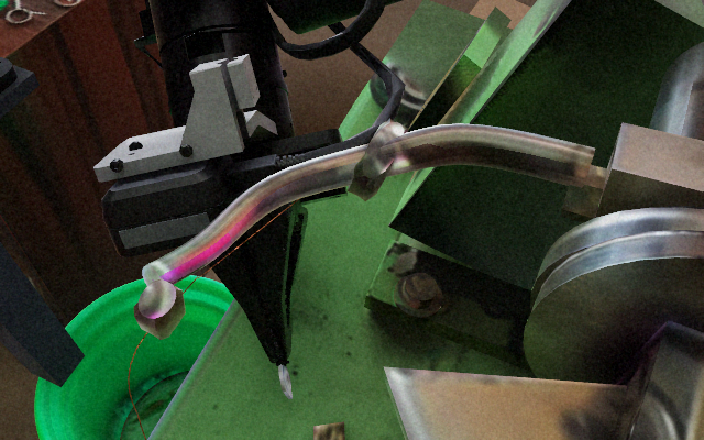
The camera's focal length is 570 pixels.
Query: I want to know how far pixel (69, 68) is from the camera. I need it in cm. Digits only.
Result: 66.1
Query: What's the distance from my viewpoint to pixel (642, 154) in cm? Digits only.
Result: 14.2
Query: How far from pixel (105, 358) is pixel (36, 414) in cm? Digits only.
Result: 14.3
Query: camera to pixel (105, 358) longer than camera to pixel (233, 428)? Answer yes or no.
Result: yes
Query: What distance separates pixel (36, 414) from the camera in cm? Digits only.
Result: 63.4
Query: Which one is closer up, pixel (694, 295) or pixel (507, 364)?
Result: pixel (694, 295)
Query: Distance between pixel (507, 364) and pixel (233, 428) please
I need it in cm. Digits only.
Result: 15.2
